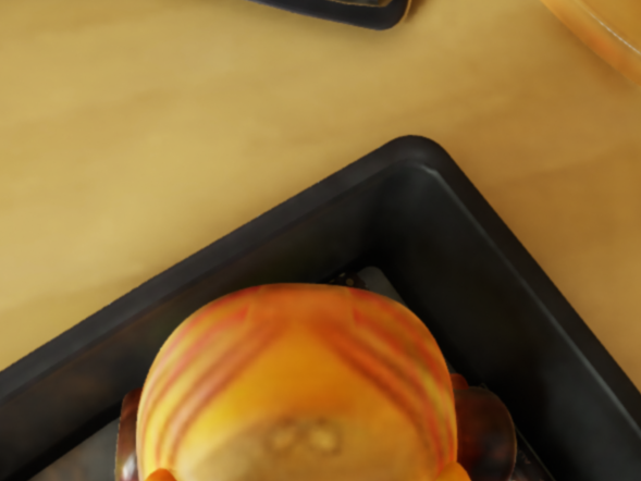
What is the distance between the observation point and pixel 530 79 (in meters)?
0.261

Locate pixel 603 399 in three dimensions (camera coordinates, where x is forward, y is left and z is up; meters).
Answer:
(0.181, -0.071, -0.040)

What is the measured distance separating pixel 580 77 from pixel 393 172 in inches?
4.20

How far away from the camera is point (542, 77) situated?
0.261 metres

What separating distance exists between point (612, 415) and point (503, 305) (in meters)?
0.038

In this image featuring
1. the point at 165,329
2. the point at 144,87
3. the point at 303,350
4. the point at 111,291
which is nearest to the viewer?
the point at 303,350

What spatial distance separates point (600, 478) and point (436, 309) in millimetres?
65

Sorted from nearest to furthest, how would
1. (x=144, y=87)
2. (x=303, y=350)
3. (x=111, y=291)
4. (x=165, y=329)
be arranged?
(x=303, y=350) → (x=165, y=329) → (x=111, y=291) → (x=144, y=87)

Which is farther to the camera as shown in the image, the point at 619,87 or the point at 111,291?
the point at 619,87

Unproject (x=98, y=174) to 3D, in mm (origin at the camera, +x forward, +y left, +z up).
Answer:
(246, 75, 22)

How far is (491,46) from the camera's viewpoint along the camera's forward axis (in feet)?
0.866

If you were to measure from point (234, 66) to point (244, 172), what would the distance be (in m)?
0.041

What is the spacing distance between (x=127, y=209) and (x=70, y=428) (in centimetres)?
7.2

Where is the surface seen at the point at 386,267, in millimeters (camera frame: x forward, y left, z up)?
(235, -22, -9)

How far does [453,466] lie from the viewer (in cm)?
15.9

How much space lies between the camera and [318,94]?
25.7cm

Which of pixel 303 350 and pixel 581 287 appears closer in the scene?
pixel 303 350

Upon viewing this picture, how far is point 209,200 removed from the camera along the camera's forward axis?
24.5 cm

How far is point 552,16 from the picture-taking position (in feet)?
0.880

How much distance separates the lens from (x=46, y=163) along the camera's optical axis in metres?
0.246

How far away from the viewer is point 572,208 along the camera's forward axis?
0.812 feet

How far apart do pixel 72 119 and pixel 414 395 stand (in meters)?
0.159

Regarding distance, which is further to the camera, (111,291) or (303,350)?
(111,291)
